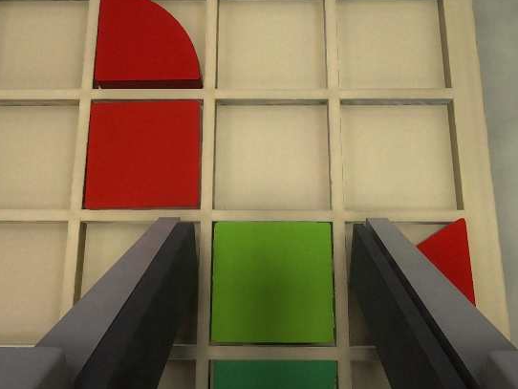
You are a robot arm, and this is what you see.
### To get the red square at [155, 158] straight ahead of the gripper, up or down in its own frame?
up

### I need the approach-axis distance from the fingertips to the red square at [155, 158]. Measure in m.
0.015 meters

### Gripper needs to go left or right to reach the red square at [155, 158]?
left

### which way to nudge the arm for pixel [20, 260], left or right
left

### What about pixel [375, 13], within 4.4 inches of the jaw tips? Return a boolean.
true

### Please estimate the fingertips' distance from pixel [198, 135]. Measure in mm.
32 millimeters

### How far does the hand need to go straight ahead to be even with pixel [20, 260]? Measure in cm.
0.7 centimeters

